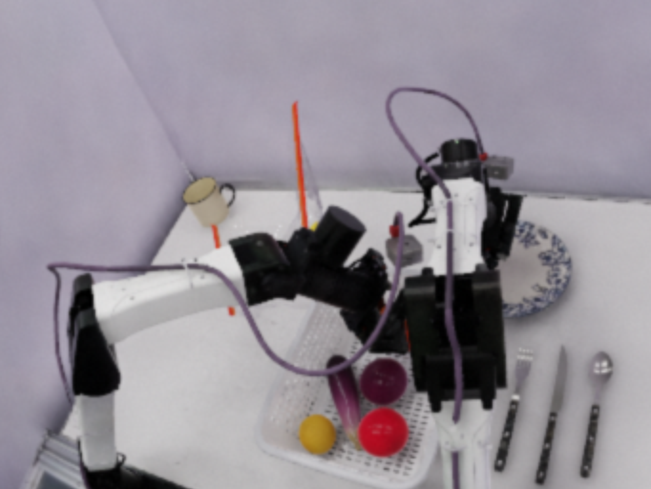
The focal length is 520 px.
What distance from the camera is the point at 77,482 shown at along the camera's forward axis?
87.1 centimetres

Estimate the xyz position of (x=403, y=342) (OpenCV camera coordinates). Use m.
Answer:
(0.114, 0.144, 0.747)

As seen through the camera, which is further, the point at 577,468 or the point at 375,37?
the point at 375,37

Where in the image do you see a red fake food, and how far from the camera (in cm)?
[382,426], 70.1 cm

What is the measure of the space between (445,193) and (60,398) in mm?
944

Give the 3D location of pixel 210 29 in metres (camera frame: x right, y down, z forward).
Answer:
(-0.239, -0.435, 0.987)

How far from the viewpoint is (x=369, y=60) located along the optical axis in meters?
0.93

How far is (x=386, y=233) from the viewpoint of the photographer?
1.05m

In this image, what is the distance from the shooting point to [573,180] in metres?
0.96

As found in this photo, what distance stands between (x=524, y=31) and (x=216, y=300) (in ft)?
2.09

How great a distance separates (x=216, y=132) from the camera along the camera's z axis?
4.006ft

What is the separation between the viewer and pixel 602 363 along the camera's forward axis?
0.71 metres

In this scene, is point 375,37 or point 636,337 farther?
point 375,37

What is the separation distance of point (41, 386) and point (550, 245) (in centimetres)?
106.9

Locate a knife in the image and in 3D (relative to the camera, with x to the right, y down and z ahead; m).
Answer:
(543,470), at (0.301, 0.319, 0.640)

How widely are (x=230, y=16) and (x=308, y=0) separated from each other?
6.87 inches

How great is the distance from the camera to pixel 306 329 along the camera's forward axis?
2.710 ft

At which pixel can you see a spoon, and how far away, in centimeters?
[598, 377], 70.8 centimeters

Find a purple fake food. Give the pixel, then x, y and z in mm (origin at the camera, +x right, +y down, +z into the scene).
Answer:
[380, 381], at (82, 206, 765)

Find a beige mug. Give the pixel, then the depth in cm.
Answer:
(205, 193), 127.4 cm

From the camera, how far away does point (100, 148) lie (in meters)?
1.10
